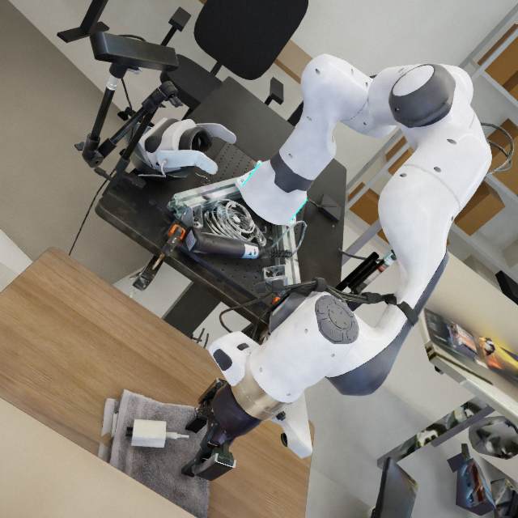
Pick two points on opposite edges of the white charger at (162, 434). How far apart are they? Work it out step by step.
Physical size ~ 8.5 cm
Edges: (132, 432), (188, 436)
Apparent size = sqrt((188 - 132)**2 + (436 - 432)**2) = 56 px
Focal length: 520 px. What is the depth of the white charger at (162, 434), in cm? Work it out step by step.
Depth = focal length * physical size / apparent size = 520 * 8.5 / 56 = 78.9 cm
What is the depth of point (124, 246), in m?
2.196
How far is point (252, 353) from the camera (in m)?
0.697
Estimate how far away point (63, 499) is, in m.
0.550
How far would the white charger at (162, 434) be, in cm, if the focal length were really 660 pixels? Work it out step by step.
Depth = focal length * physical size / apparent size = 660 * 8.5 / 56 = 100.2 cm
